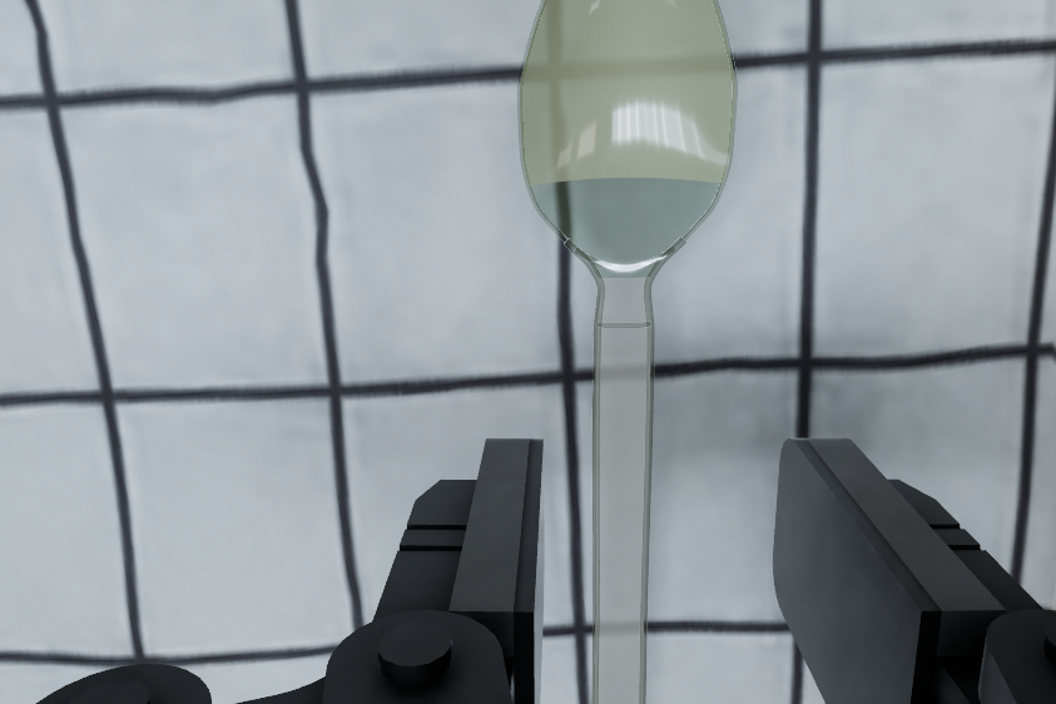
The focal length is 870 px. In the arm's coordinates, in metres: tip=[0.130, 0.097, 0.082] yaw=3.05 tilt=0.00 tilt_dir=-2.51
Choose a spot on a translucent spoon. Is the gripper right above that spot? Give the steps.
Translucent spoon: pixel (601, 127)
Where the gripper would land: (635, 422)
Offset right in the image ≈ -0.006 m
Offset up in the image ≈ 0.045 m
Image right, in the arm's axes = (cos(yaw), sin(yaw)) = (cos(3.05), sin(3.05)) = (-0.996, 0.091)
Image up, in the arm's axes = (-sin(yaw), cos(yaw)) = (-0.091, -0.996)
Move = offset right * image right + offset up * image up = -0.006 * (-0.996, 0.091) + 0.045 * (-0.091, -0.996) = (0.002, -0.045) m
Goal = tip + move = (0.130, 0.097) + (0.002, -0.045) = (0.132, 0.052) m
Distance to move = sqrt(0.002^2 + (-0.045)^2) = 0.045 m
Lined up (within 0.02 m)? 0.045 >= 0.02, so no
